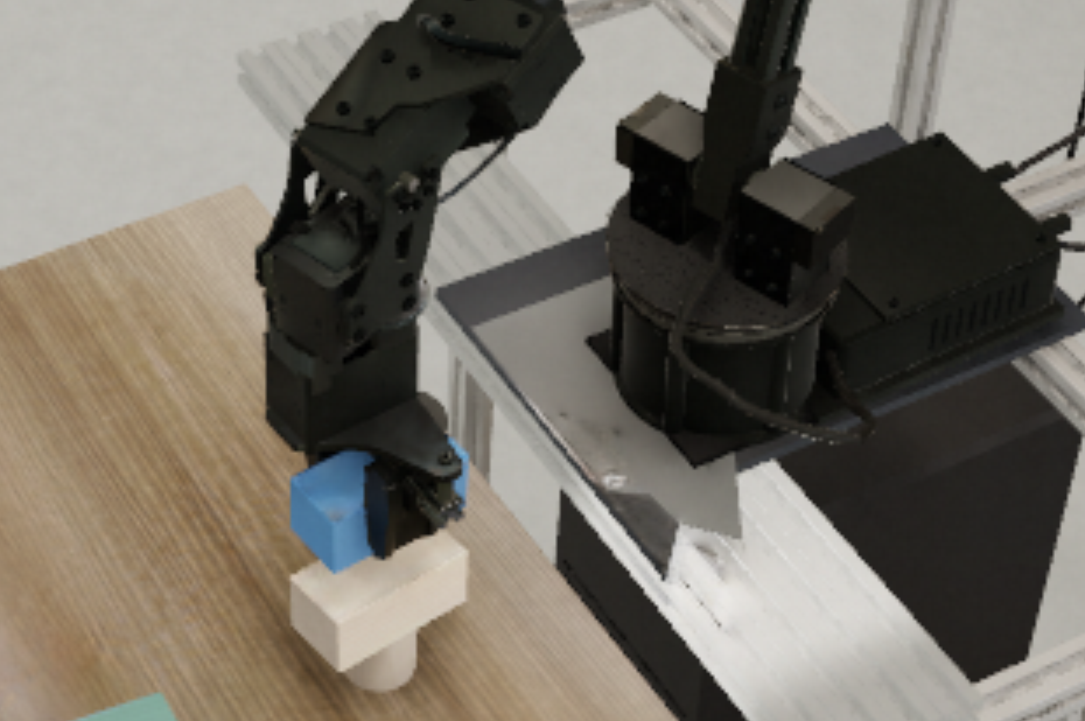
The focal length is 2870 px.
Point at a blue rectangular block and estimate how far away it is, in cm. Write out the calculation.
Pixel: (320, 516)
Opposite edges: (332, 458), (332, 569)
Size in the image = 569 − 458 = 111 px
Actual size ≈ 4.0 cm
Distance = focal length × actual size / size in the image = 2870 × 4.0 / 111 = 103.4 cm
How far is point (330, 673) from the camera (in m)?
1.119
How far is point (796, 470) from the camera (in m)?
1.547
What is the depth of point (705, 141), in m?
1.154
